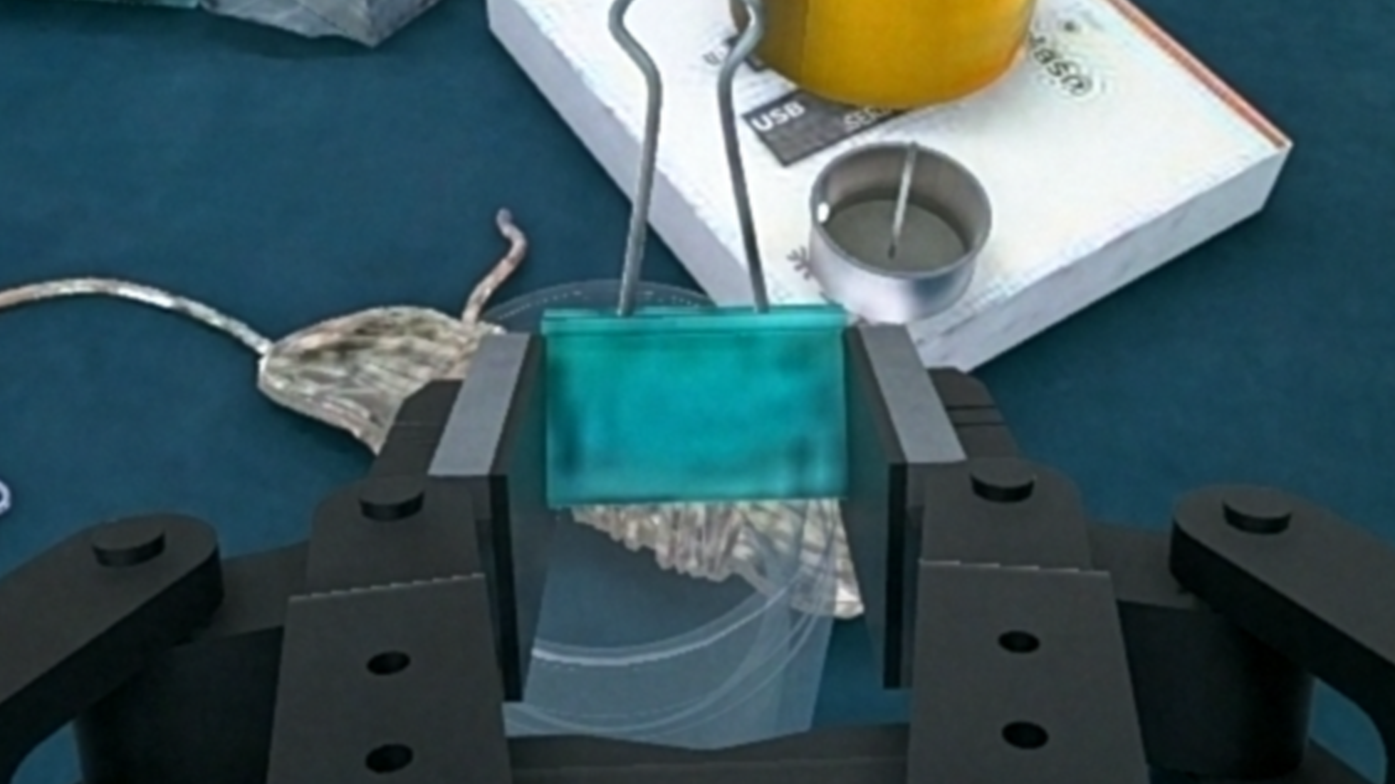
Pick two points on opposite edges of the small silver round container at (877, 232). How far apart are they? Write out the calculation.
Physical size ≈ 4.9 cm
Edge pixels: (808, 232), (989, 232)
Size in pixels = 989 − 808 = 181 px
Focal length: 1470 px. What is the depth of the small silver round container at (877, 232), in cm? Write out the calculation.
Depth = focal length × physical size / size in pixels = 1470 × 4.9 / 181 = 39.8 cm
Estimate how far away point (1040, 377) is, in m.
0.435
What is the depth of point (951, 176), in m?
0.417
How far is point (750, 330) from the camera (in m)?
0.153
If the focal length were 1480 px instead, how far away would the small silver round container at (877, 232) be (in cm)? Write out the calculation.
Depth = focal length × physical size / size in pixels = 1480 × 4.9 / 181 = 40.1 cm
